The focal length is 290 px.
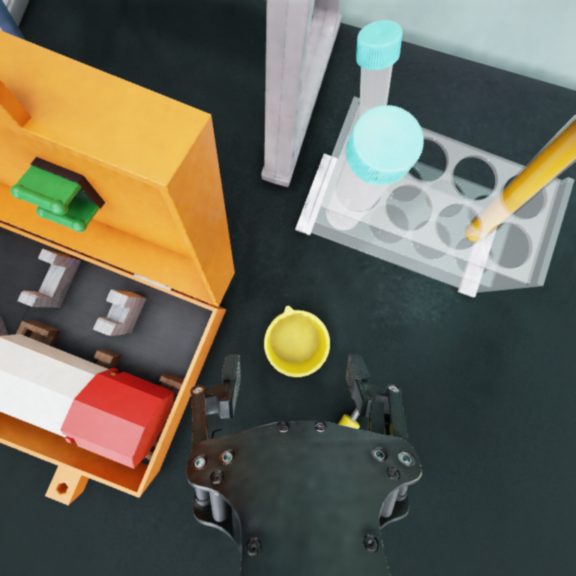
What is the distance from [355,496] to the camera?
0.102 meters

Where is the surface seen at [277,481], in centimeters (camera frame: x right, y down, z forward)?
(-0.4, 7.0, 10.6)

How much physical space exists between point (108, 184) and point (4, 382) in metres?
0.152

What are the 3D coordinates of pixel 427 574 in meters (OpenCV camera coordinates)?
(0.117, 0.239, 0.245)

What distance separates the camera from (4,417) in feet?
0.755

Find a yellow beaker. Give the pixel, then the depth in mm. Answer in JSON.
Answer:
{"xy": [297, 351], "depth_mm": 252}

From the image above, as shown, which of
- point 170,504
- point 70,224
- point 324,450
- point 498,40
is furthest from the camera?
point 498,40

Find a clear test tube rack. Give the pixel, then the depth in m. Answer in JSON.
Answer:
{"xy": [436, 222], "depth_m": 0.191}

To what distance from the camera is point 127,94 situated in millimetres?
91

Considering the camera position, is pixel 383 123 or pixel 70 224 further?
pixel 70 224

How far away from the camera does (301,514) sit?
9.6 cm

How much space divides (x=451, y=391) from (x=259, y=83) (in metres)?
0.329

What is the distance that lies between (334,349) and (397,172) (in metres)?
0.162

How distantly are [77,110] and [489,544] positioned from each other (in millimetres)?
391

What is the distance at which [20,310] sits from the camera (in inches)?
9.71

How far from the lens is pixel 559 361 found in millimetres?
262

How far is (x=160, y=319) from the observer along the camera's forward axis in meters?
0.250

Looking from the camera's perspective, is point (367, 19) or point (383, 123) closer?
point (383, 123)

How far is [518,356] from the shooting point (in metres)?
0.262
